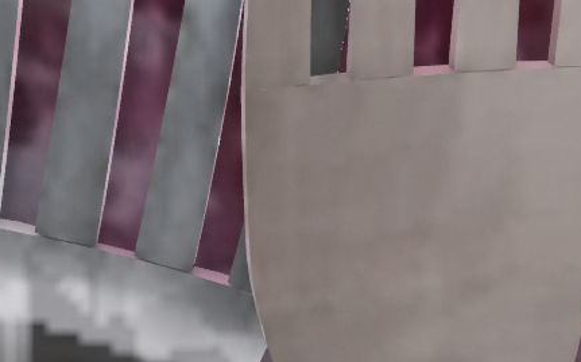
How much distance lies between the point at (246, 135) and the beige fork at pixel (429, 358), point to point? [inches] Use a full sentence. The Euclidean distance from the point at (246, 135) to the beige fork at pixel (429, 358) measures 0.9 in.
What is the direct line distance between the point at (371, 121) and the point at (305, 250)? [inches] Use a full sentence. Going straight from the point at (371, 121) to the point at (305, 250) covers 0.4 in.
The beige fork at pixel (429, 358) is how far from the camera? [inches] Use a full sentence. From where the picture was taken, the beige fork at pixel (429, 358) is about 3.2 in away.
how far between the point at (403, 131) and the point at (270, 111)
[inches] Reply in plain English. Straight-line distance, the point at (403, 131) to the point at (270, 111): 0.4 in.
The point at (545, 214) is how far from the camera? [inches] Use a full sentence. From the lens, the point at (545, 214) is about 3.1 in away.
